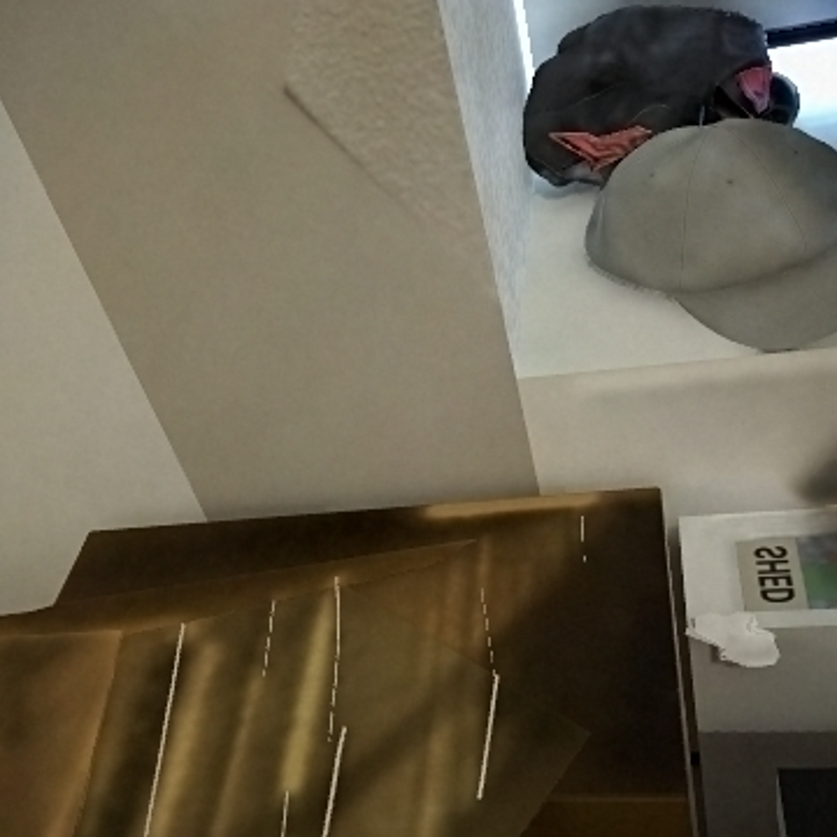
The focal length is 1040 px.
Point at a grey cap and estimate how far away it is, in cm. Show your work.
Location: (824, 268)
Endpoints: (713, 329), (820, 139)
Span in the image = sqrt((820 - 713)**2 + (329 - 139)**2) = 218 px
Real span ~ 16.6 cm
Distance = focal length * real span / span in the image = 1040 * 16.6 / 218 = 79.2 cm
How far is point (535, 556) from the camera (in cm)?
78.3
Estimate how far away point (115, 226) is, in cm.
74.1
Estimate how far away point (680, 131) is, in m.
0.800
